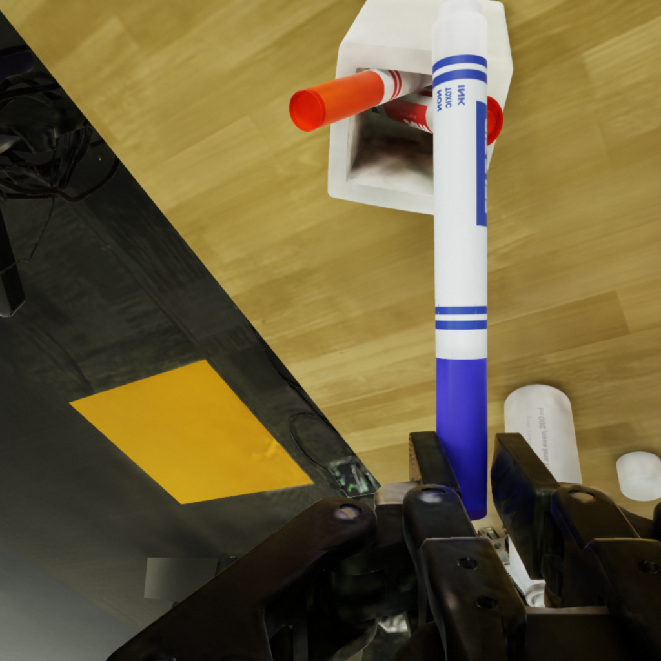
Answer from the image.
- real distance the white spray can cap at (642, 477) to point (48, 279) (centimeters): 152
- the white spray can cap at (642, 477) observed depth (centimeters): 45
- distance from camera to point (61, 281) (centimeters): 156
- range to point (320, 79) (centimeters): 33
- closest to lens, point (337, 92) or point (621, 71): point (337, 92)
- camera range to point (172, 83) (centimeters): 34
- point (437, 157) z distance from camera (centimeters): 15
